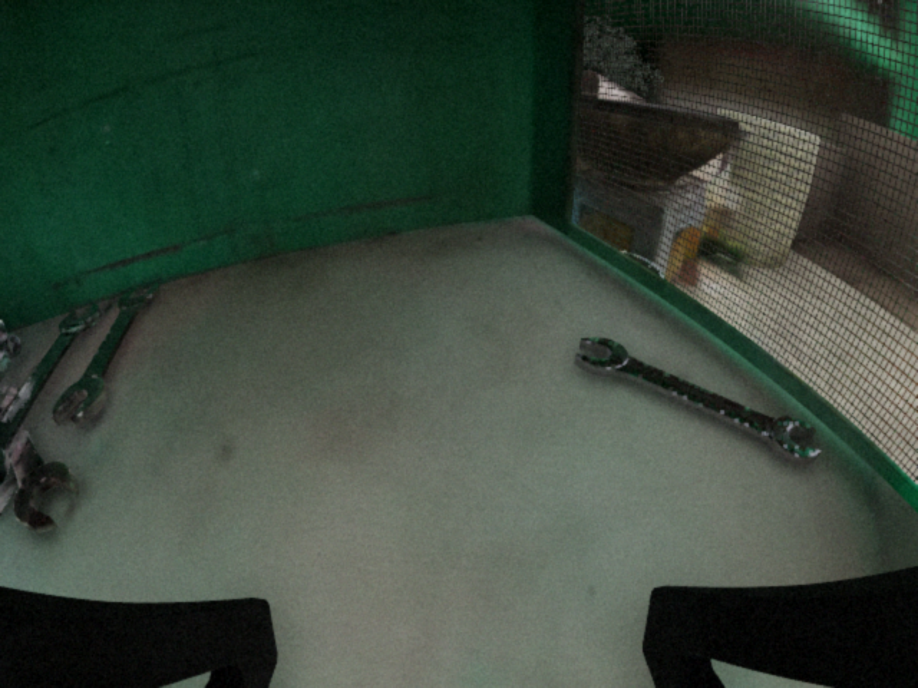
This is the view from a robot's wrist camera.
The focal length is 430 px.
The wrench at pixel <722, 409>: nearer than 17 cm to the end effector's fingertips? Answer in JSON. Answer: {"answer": true}
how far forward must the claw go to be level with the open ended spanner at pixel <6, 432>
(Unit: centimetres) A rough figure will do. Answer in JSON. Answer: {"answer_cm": 6}
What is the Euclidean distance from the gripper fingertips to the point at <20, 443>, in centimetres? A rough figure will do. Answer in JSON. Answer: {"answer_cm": 22}
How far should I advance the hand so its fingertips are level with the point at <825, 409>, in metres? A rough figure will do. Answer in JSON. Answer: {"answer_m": 0.08}
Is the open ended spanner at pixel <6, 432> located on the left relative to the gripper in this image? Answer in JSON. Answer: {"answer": true}
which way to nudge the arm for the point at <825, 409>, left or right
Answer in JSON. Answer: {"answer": "right"}
